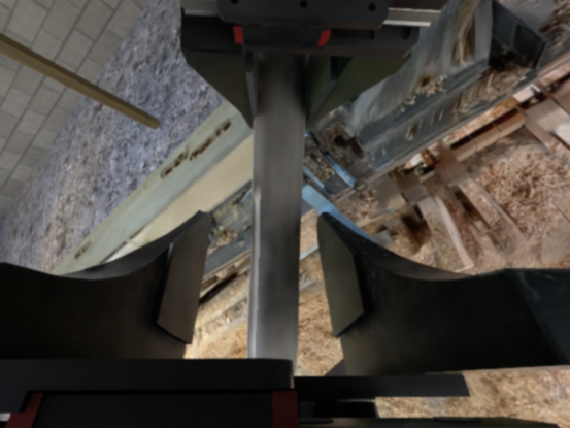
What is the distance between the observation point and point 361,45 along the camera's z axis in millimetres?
92

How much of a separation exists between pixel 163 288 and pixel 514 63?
1.552 feet

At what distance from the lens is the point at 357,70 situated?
0.351 ft

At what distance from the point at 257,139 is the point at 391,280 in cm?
10.6

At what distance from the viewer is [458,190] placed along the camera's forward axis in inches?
31.49

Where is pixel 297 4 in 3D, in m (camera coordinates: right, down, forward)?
(0.003, -0.061, 0.078)

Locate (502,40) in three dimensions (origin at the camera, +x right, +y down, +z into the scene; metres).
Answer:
(0.276, -0.221, 0.366)

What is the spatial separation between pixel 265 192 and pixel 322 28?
77mm

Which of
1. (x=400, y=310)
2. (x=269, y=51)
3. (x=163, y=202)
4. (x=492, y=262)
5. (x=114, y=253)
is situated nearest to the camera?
(x=400, y=310)

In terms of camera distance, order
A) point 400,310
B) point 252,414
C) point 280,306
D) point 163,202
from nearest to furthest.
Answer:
1. point 252,414
2. point 400,310
3. point 280,306
4. point 163,202

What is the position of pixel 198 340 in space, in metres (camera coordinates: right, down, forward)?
(-0.499, 0.723, 1.429)

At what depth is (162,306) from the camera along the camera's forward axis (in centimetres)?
8.2

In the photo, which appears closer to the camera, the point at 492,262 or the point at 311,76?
the point at 311,76

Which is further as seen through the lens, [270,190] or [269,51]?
[270,190]

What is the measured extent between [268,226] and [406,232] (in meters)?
0.835

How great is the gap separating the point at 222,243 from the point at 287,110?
0.436 metres

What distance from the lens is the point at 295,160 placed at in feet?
0.485

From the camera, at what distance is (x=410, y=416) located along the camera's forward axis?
0.900m

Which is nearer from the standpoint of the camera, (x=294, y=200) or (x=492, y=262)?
(x=294, y=200)

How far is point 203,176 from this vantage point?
322 millimetres

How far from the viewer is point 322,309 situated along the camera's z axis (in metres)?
1.092

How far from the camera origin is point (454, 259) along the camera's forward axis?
756 mm

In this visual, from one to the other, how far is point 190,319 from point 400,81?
1.147 ft
